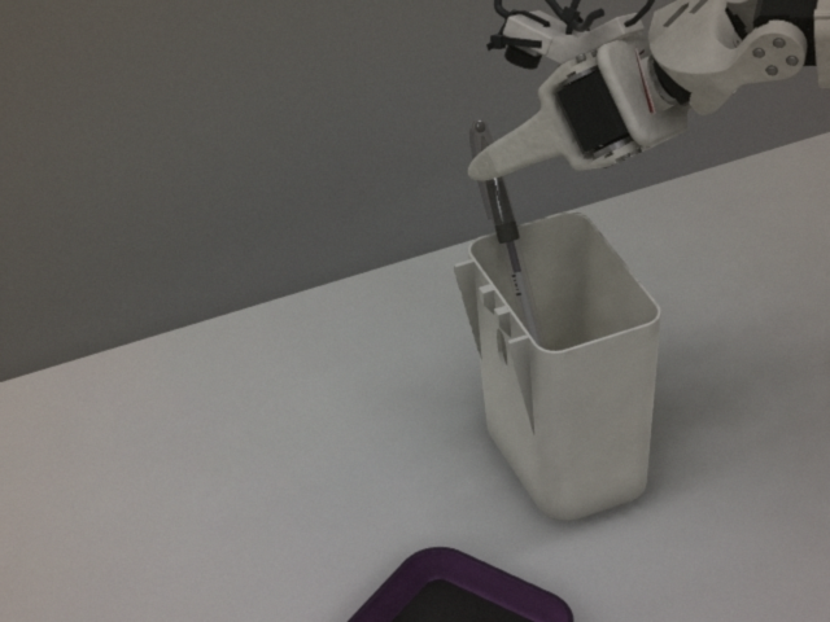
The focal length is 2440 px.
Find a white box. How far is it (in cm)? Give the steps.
Location: (598, 363)
Edge pixels: (542, 219), (604, 510)
Span in pixels = sqrt((604 - 542)^2 + (510 - 219)^2) = 298 px
Actual span: about 13.8 cm
Depth = focal length * actual span / span in pixels = 2440 * 13.8 / 298 = 113.0 cm
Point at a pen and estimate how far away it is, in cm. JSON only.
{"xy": [524, 289], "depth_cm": 111.1}
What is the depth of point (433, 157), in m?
1.867
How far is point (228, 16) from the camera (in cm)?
171.8
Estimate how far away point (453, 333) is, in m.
1.233
